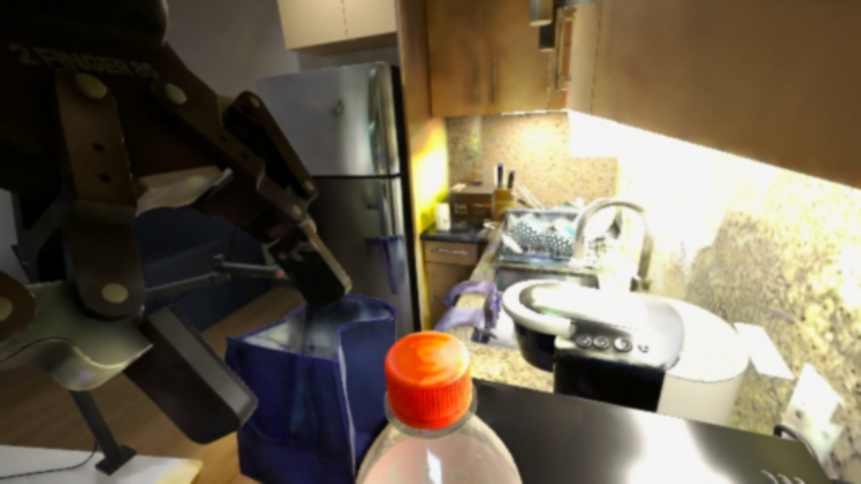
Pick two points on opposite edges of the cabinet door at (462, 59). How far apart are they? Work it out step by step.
True size ≈ 28.8 cm
Edge pixels: (429, 59), (485, 59)
Size in pixels = 485 - 429 = 56 px
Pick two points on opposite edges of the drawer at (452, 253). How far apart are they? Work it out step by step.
True size ≈ 28.9 cm
Edge pixels: (425, 251), (477, 255)
Size in pixels = √((477 - 425)² + (255 - 251)²) = 52 px
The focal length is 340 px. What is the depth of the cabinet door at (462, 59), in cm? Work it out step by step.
Depth = focal length × true size / size in pixels = 340 × 28.8 / 56 = 174.9 cm
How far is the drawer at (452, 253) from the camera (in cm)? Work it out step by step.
Depth = focal length × true size / size in pixels = 340 × 28.9 / 52 = 189.0 cm
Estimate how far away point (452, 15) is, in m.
1.617
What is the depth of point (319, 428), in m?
0.680
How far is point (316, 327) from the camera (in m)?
0.962
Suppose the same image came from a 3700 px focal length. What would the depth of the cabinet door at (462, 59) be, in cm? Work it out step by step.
Depth = focal length × true size / size in pixels = 3700 × 28.8 / 56 = 1902.9 cm
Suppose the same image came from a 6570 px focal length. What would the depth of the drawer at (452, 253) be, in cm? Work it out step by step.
Depth = focal length × true size / size in pixels = 6570 × 28.9 / 52 = 3651.4 cm
